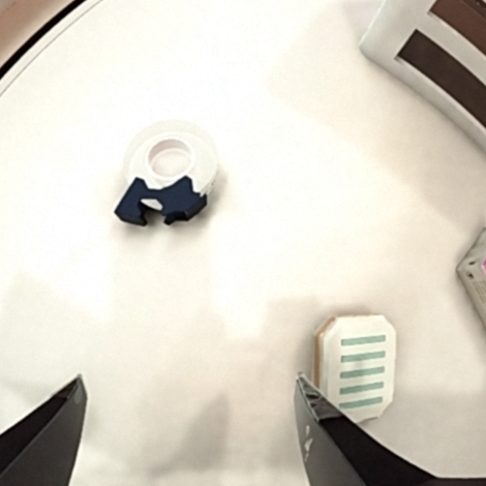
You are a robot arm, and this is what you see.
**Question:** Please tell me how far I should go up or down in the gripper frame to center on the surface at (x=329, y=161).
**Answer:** Up 8 centimetres.

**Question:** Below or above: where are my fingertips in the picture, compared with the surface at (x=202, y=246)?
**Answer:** Below.

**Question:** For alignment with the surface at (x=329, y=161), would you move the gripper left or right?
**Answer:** Right.

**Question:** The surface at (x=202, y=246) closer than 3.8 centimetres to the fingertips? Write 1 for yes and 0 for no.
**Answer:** 0

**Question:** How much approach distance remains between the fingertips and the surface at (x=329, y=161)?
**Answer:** 10 centimetres.

